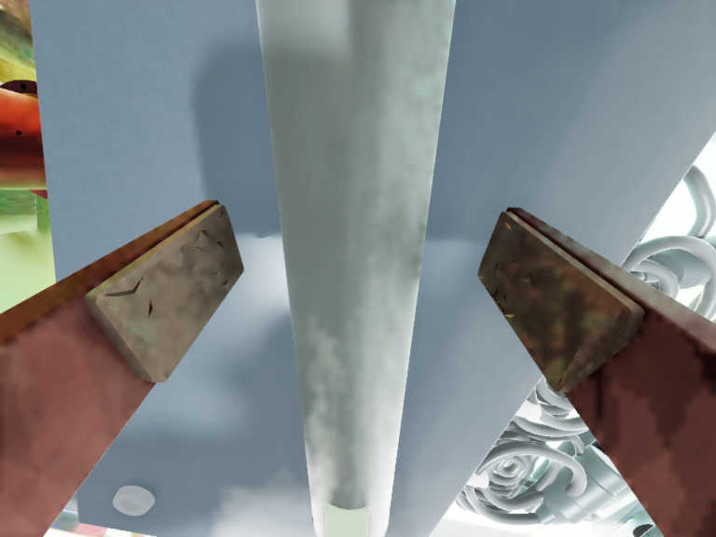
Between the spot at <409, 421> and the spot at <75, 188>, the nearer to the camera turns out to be the spot at <75, 188>.
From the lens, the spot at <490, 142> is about 3.2 inches away.
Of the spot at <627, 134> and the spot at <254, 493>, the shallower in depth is the spot at <627, 134>.
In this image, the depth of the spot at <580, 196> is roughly 3.4 inches.
